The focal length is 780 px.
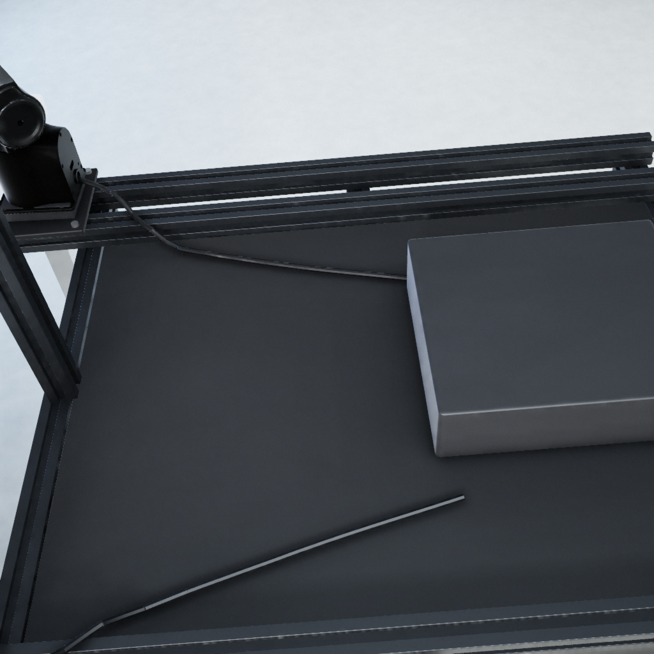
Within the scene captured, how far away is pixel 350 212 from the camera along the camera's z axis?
3.124 feet

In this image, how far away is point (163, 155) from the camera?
7.641ft

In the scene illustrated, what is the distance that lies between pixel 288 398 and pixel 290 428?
37mm

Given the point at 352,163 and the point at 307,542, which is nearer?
the point at 307,542

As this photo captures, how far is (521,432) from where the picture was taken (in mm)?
709

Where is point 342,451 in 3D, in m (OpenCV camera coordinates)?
(0.014, 0.118, 0.747)

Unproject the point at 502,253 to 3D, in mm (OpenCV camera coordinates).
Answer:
(181, -76, 812)

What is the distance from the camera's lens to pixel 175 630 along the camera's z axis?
642mm

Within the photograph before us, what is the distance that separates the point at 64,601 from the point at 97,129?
6.663 feet

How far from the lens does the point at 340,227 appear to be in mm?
960

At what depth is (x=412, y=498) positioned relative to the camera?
70.9cm

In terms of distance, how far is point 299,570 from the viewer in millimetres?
670

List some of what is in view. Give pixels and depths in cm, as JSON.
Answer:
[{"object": "thin dark cable", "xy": [344, 272], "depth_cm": 90.1}]

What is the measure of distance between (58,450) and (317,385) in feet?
0.868

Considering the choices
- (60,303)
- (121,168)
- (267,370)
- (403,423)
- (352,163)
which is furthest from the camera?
(121,168)

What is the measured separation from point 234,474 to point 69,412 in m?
0.201

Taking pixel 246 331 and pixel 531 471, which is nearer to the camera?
pixel 531 471

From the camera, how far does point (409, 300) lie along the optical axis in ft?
2.830
